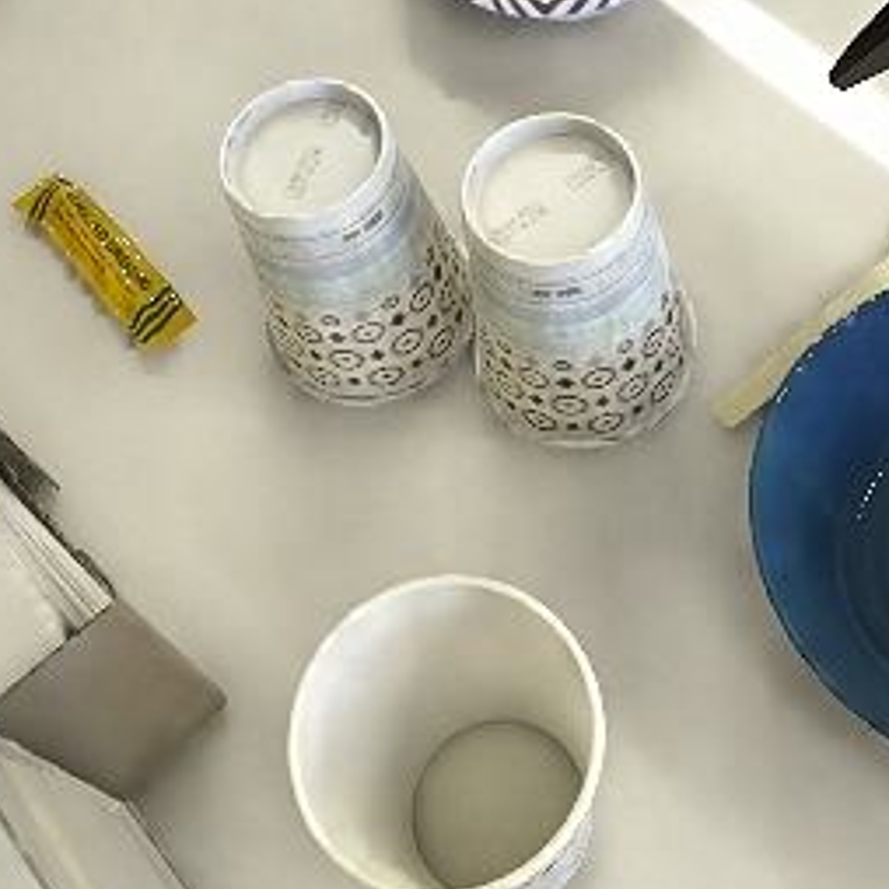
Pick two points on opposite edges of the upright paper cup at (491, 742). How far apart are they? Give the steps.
Physical size ≈ 8.8 cm
Endpoints: (287, 732), (603, 748)
Apparent size = √((603 - 287)² + (748 - 732)²) = 316 px
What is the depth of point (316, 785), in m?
0.441
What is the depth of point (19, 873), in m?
0.422
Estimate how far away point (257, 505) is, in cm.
60.1
